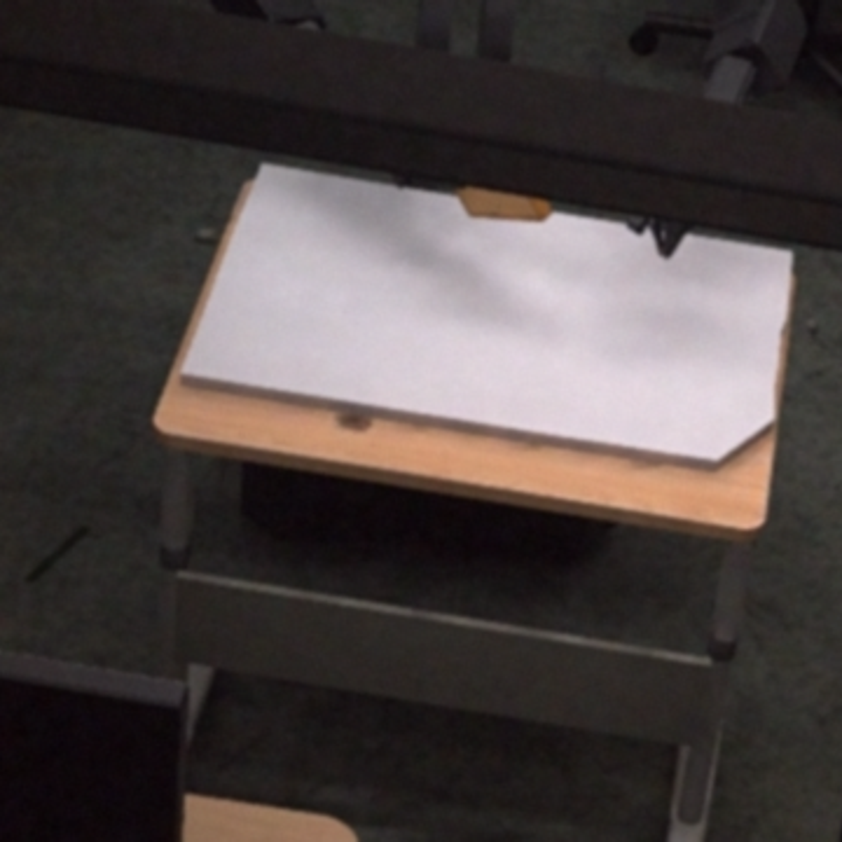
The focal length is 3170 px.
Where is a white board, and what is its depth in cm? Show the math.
Pixel: (480, 344)
Opposite edges: (217, 274), (778, 367)
Size in pixels = √((778 - 217)² + (367 - 274)²) = 569 px
Actual size ≈ 78.1 cm
Depth = focal length · actual size / size in pixels = 3170 · 78.1 / 569 = 435.1 cm
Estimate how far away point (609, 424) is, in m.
4.223
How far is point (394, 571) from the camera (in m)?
5.027
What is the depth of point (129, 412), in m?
5.238
